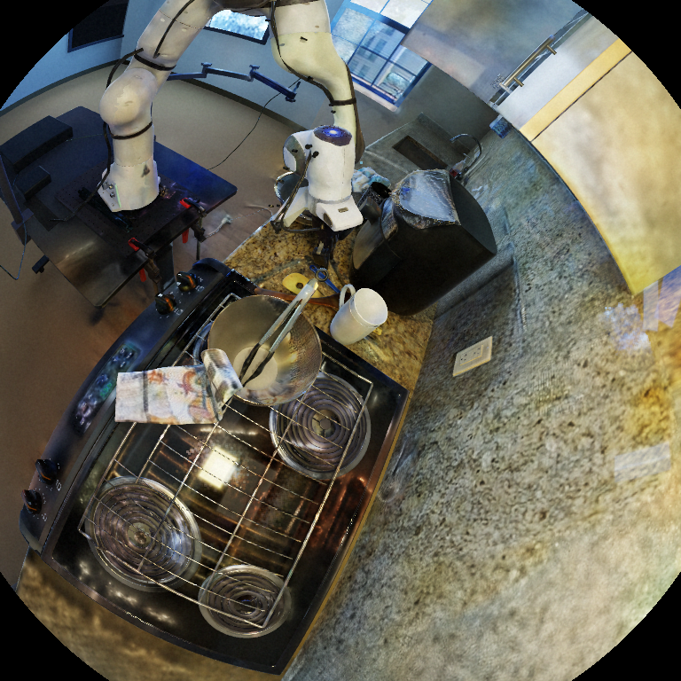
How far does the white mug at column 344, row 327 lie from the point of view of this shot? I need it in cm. 63.7 centimeters
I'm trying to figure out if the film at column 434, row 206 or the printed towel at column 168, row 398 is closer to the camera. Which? the printed towel
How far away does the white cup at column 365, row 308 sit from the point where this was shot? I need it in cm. 67.6 centimeters
